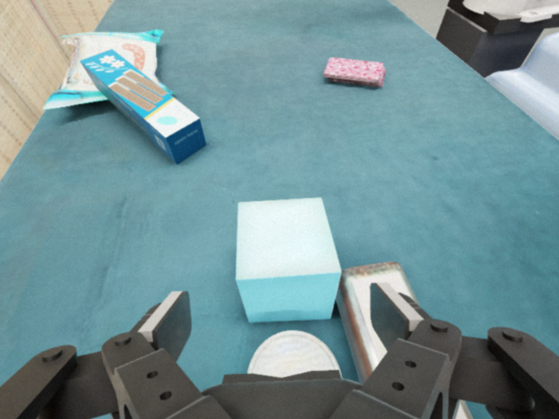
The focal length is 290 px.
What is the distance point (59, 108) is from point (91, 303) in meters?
0.36

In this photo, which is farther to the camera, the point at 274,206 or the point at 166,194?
the point at 166,194

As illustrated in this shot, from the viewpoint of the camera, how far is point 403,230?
297 millimetres

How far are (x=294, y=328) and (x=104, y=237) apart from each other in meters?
0.21

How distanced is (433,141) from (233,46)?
0.42 metres

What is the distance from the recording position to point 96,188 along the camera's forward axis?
1.122 feet

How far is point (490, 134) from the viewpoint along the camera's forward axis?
0.39m

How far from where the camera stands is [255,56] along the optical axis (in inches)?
21.49

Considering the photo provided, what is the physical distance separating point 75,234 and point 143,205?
0.07 m

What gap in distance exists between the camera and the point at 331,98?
0.45 m

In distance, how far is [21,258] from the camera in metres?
0.28

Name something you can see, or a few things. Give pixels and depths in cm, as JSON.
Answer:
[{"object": "light blue cube", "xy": [274, 245], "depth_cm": 20.7}, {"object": "blue cookie box", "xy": [146, 114], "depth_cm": 34.6}]

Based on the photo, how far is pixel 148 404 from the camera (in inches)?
2.41

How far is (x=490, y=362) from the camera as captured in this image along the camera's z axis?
86 mm

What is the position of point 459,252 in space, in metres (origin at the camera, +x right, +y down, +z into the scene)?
(0.170, 0.041, 0.280)

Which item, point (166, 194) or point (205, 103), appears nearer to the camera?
point (166, 194)

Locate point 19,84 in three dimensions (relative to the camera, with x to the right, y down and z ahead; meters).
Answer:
(-0.600, -0.289, 0.662)

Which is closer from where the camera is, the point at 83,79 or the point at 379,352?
the point at 379,352
